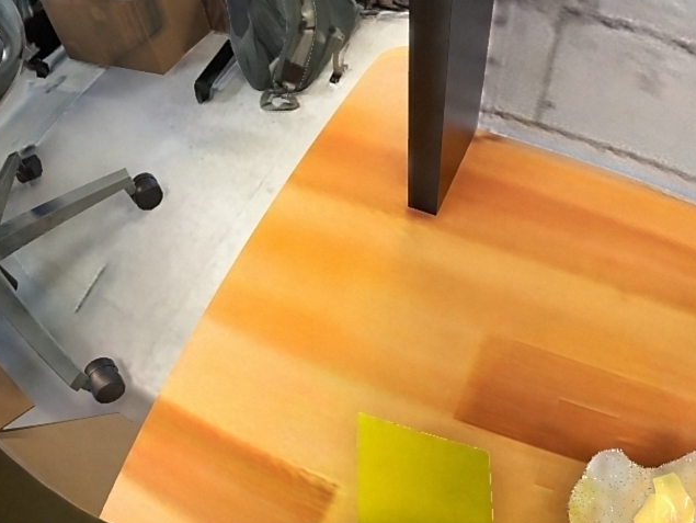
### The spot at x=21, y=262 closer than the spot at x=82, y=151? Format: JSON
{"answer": true}

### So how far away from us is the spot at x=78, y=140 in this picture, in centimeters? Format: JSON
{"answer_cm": 113.2}

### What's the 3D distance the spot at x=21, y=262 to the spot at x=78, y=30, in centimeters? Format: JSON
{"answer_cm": 72.0}

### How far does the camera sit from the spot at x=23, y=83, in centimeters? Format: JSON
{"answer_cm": 135.5}

